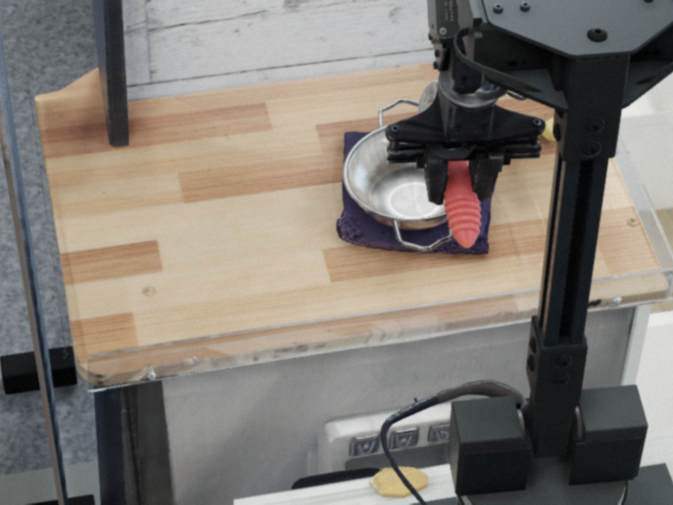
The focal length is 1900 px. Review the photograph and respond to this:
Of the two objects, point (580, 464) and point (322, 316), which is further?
point (322, 316)

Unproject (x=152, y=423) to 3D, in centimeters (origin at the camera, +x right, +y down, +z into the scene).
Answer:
(-15.4, 14.3, 159.2)

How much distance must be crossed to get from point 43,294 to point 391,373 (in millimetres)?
825

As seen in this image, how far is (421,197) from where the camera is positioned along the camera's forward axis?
1.316 metres

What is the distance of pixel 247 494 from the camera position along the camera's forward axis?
1.385 meters

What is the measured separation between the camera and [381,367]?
1307 mm

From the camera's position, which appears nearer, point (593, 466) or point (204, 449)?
point (593, 466)

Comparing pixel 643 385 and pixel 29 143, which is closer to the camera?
pixel 643 385

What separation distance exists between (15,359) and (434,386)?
740 millimetres

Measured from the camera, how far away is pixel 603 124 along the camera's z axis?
84.6cm

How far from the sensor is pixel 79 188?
4.361 feet

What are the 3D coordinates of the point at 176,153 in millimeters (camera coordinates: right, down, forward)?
(-114, -70, 1354)

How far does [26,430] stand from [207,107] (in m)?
0.655

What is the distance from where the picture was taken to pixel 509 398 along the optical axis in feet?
3.338

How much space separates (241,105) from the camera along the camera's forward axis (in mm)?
1389

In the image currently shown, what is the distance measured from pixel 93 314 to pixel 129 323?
2.5 centimetres

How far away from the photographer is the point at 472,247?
50.61 inches
